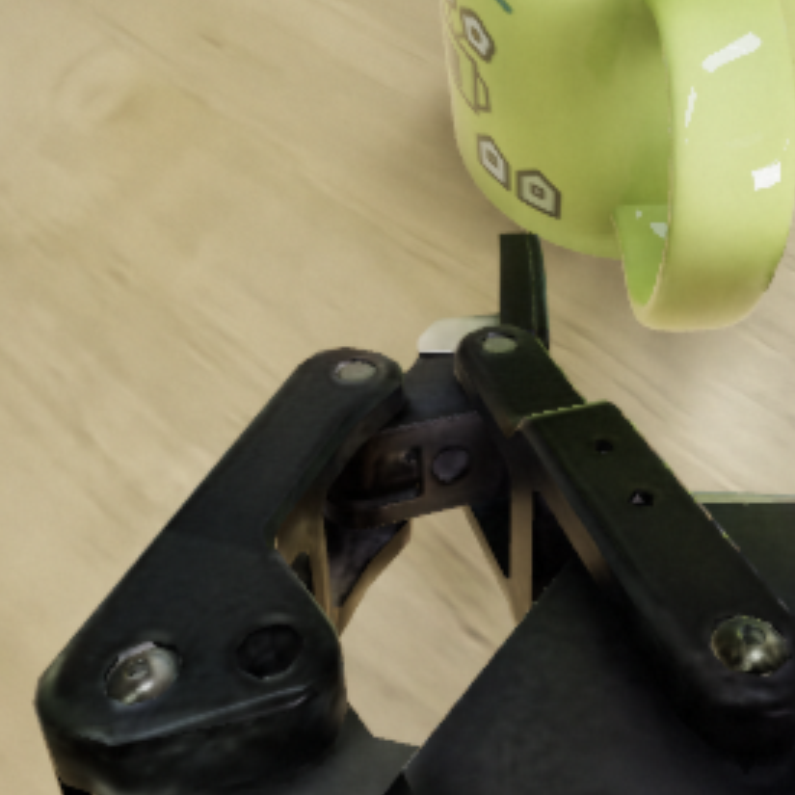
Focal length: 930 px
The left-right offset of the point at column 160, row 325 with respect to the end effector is 4.1 inches to the left.
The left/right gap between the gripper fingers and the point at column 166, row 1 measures 4.7 inches to the left.
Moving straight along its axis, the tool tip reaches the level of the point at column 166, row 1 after 4.0 inches.
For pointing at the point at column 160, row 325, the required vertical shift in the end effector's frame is down.
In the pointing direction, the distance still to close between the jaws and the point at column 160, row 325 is 0.8 inches.
